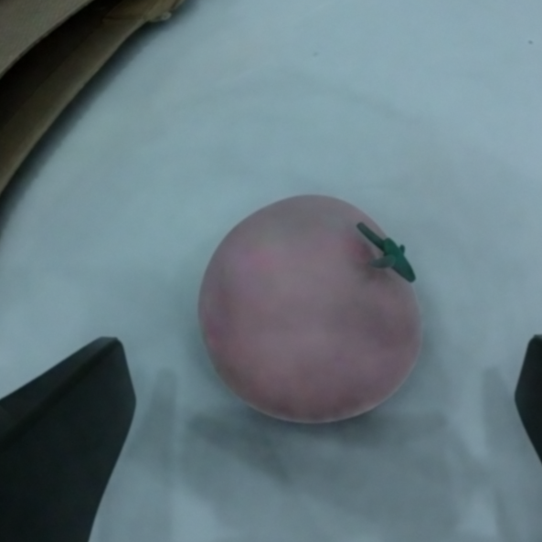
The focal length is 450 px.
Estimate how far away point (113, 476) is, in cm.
12.8
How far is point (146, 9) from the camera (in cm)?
19.9
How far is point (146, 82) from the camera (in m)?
0.198
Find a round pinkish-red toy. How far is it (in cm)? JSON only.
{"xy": [342, 336], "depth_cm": 9.5}
